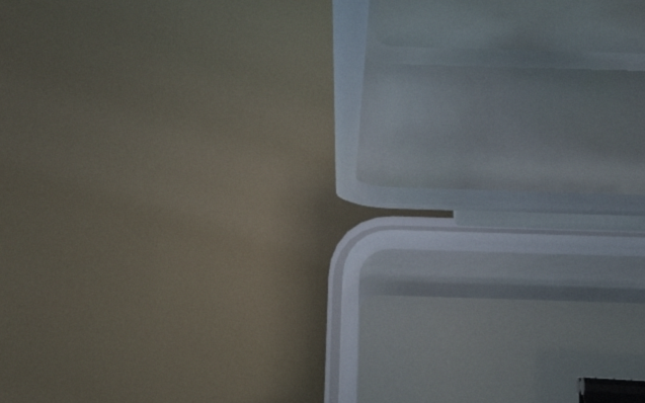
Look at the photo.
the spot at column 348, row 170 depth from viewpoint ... 8.2 centimetres
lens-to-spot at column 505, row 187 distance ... 10.0 centimetres
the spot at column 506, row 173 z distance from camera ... 10.0 centimetres
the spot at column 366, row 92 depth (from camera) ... 10.1 centimetres
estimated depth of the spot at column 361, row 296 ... 14.0 centimetres
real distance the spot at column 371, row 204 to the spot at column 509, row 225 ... 1.7 centimetres
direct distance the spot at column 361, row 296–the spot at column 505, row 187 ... 4.7 centimetres
